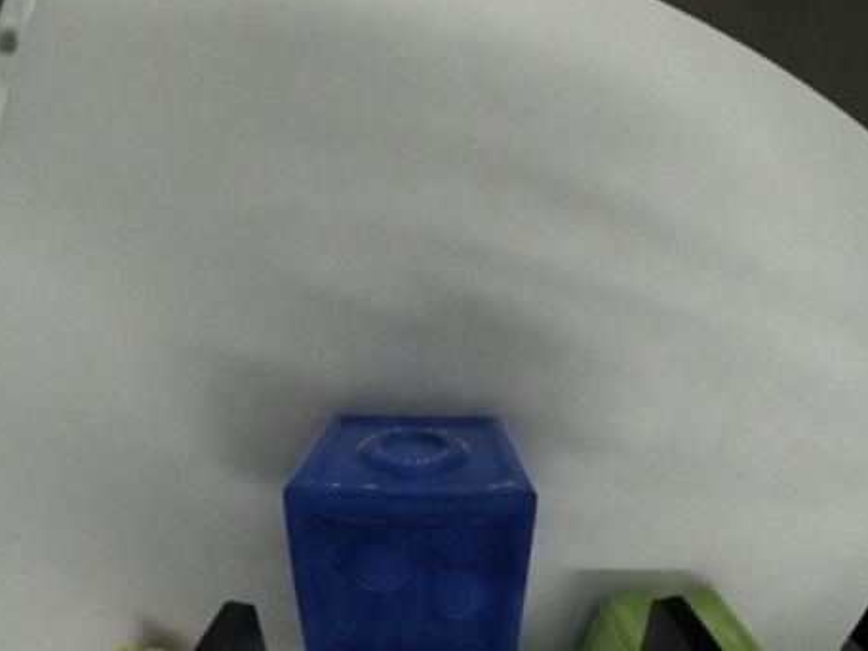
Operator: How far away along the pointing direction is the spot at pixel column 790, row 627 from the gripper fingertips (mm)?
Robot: 60 millimetres
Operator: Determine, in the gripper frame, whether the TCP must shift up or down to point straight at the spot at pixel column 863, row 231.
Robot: Up
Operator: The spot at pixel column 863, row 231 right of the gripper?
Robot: Yes
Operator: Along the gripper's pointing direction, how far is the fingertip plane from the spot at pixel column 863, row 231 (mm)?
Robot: 54 millimetres
